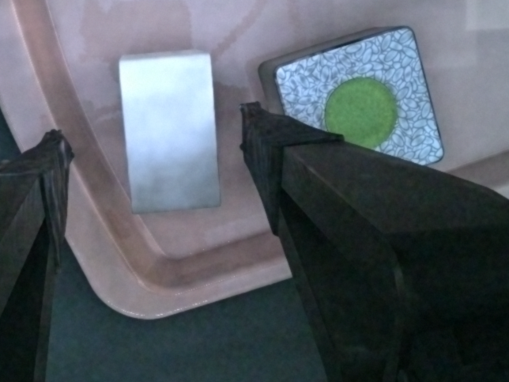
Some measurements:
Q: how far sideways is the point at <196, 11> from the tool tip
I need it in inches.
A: 0.6 inches right
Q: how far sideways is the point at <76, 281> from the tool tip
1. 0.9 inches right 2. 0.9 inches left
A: 2.
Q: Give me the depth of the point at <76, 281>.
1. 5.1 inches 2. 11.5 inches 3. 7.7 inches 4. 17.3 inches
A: 3.
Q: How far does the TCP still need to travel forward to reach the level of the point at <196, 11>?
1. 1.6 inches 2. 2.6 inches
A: 1.
